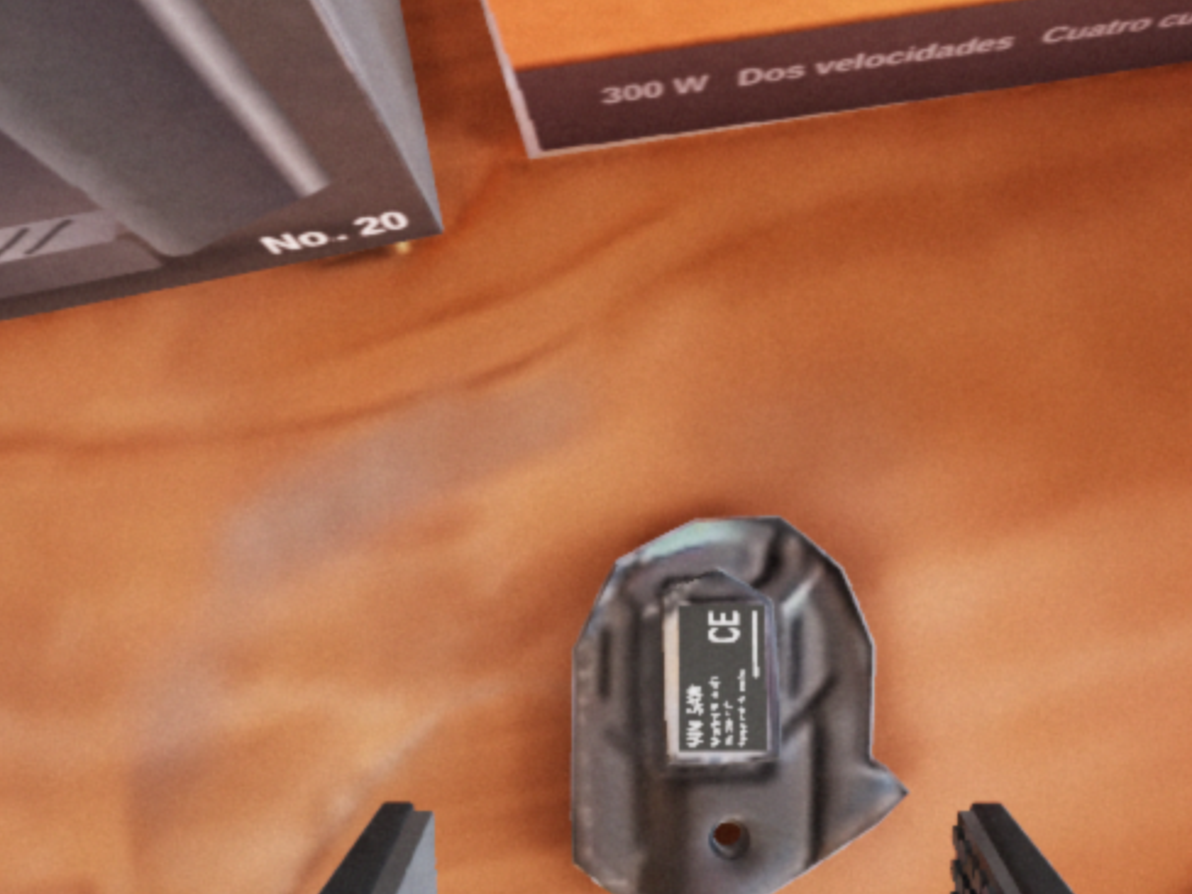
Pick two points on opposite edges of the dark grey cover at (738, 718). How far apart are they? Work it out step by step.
Physical span: about 6.3 cm
Edges: (572, 718), (874, 718)
Span in the image = 874 - 572 = 302 px
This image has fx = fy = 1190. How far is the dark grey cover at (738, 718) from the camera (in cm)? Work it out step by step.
Depth = focal length * physical span / span in the image = 1190 * 6.3 / 302 = 24.8 cm
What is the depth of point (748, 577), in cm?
25.1
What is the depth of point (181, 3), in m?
0.171
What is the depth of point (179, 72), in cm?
18.8
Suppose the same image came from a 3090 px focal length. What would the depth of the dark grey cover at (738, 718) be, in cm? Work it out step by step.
Depth = focal length * physical span / span in the image = 3090 * 6.3 / 302 = 64.5 cm
